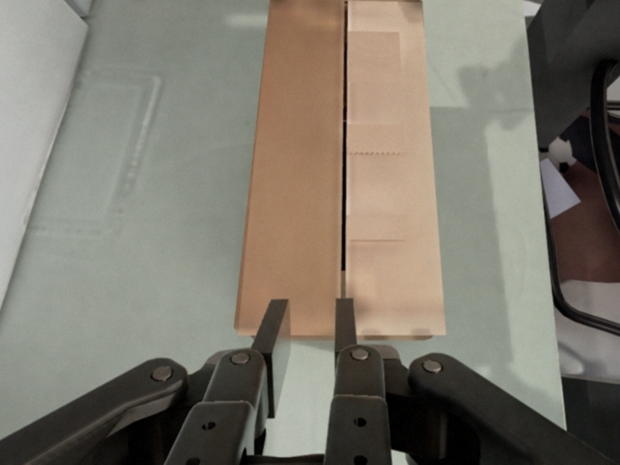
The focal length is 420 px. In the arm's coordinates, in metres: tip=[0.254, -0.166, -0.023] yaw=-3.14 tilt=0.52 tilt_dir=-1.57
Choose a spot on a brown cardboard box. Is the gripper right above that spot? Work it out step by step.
Brown cardboard box: pixel (309, 85)
Spot straight below the gripper: (320, 329)
Gap right in the image ≈ -0.010 m
Gap up in the image ≈ 0.144 m
Image right, in the arm's axes = (cos(yaw), sin(yaw)) = (cos(-3.14), sin(-3.14)) = (-1.000, -0.002)
Image up, in the arm's axes = (-sin(yaw), cos(yaw)) = (0.002, -1.000)
Move = gap right × image right + gap up × image up = -0.010 × (-1.000, -0.002) + 0.144 × (0.002, -1.000) = (0.010, -0.144) m
Goal = tip + move = (0.254, -0.166) + (0.010, -0.144) = (0.264, -0.310) m
Length of the move = √(0.010² + (-0.144)²) = 0.144 m
Lined up (within 0.02 m)? 0.144 ≥ 0.02, so no
